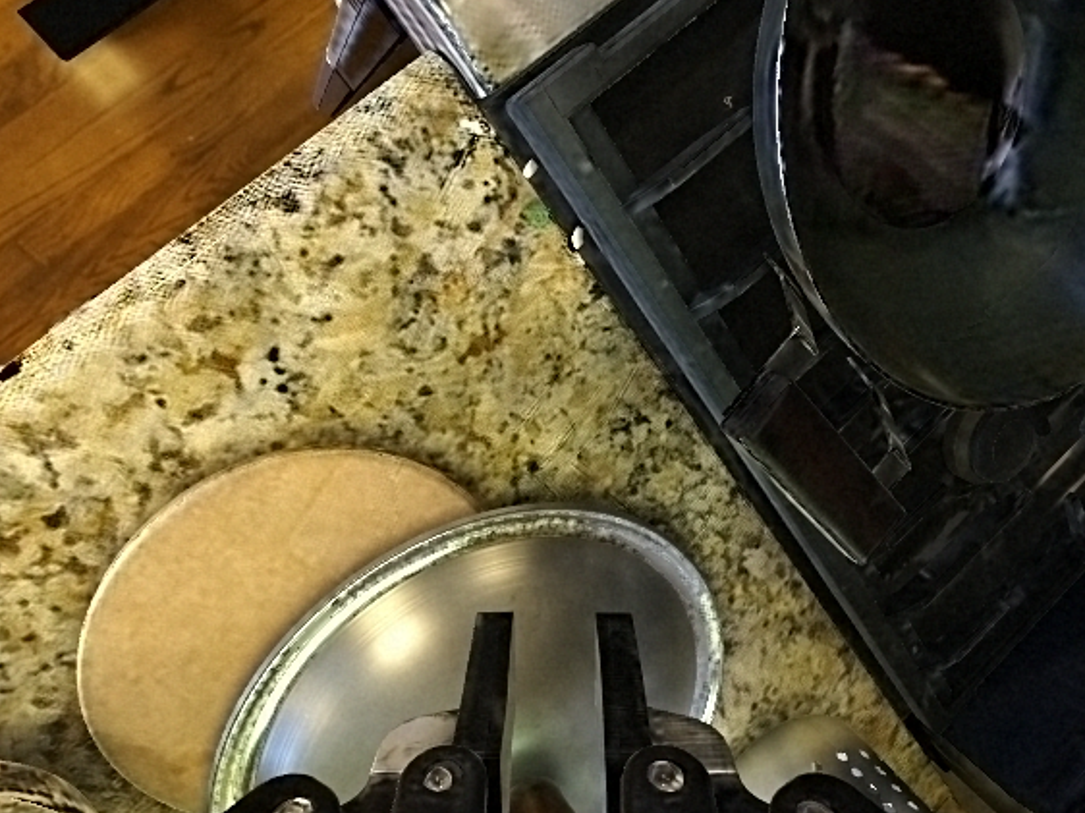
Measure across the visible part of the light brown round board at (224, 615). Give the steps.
True span ≈ 16.2 cm
Opposite edges: (100, 751), (378, 448)
Span in pixels = √((378 − 100)² + (751 − 448)²) = 411 px
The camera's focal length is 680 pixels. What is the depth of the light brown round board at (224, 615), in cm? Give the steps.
Distance from the camera = focal length × true span ÷ span in pixels = 680 × 16.2 ÷ 411 = 26.8 cm
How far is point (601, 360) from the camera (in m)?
0.327
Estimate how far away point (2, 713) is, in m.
0.266
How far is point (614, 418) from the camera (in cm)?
33.7
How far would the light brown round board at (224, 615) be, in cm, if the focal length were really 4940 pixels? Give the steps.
Distance from the camera = focal length × true span ÷ span in pixels = 4940 × 16.2 ÷ 411 = 194.7 cm
